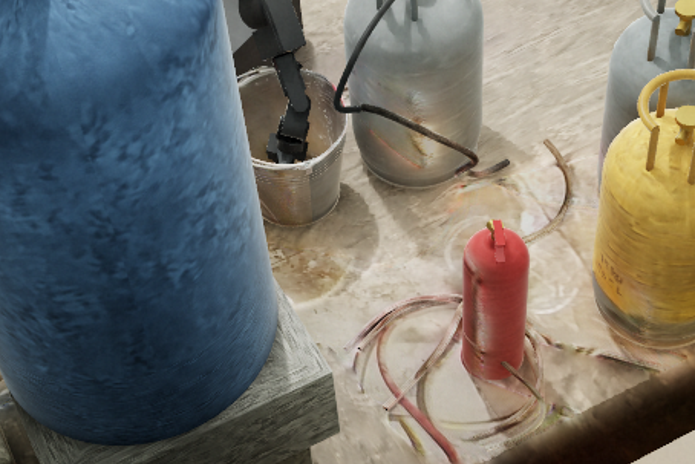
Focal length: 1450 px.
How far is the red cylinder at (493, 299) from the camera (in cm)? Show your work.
True span ≈ 14.2 cm
Edge pixels: (462, 299), (527, 299)
Span in the image = 527 − 462 = 65 px
Depth = focal length × true span ÷ span in the image = 1450 × 14.2 ÷ 65 = 316.8 cm
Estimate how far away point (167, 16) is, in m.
2.29
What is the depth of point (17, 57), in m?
2.24
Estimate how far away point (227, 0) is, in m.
3.99
